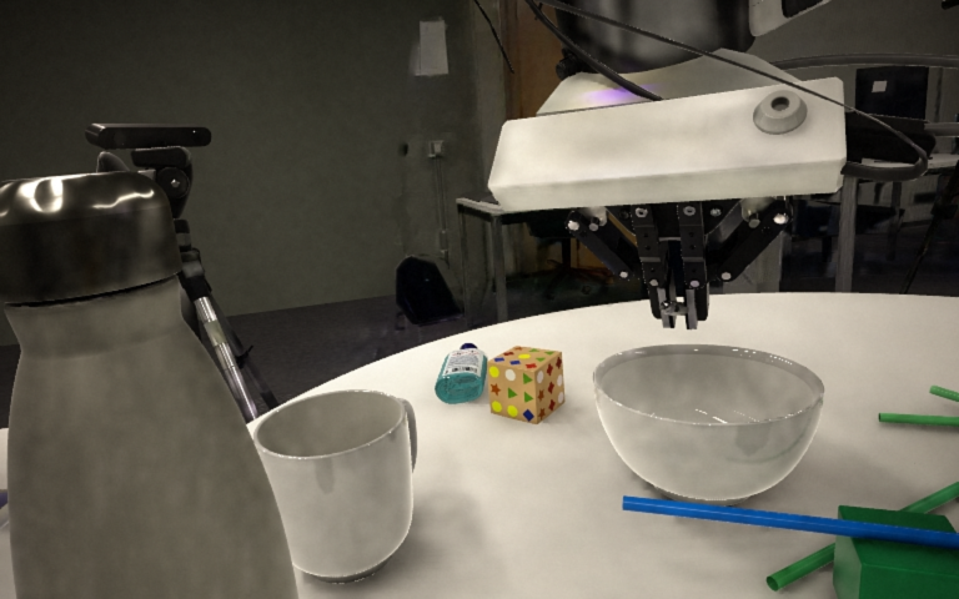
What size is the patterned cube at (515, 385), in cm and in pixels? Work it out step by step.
Real size ≈ 7.4 cm
Opposite edges: (488, 387), (564, 382)
Apparent size = √((564 − 488)² + (387 − 382)²) = 76 px
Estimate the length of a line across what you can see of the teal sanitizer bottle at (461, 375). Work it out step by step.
Real size ≈ 4.7 cm
Opposite edges: (440, 371), (485, 380)
Apparent size = √((485 − 440)² + (380 − 371)²) = 46 px
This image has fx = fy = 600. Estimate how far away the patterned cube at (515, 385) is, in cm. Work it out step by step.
Depth = focal length × real size / apparent size = 600 × 7.4 / 76 = 58.4 cm
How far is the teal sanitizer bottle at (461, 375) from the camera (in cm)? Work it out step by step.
Depth = focal length × real size / apparent size = 600 × 4.7 / 46 = 61.3 cm
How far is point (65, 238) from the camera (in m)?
0.135
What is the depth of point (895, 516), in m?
0.307
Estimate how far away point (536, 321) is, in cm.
87.1
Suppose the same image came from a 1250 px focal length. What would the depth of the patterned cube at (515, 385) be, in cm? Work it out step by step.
Depth = focal length × real size / apparent size = 1250 × 7.4 / 76 = 121.7 cm
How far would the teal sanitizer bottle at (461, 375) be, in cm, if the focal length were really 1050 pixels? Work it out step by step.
Depth = focal length × real size / apparent size = 1050 × 4.7 / 46 = 107.3 cm
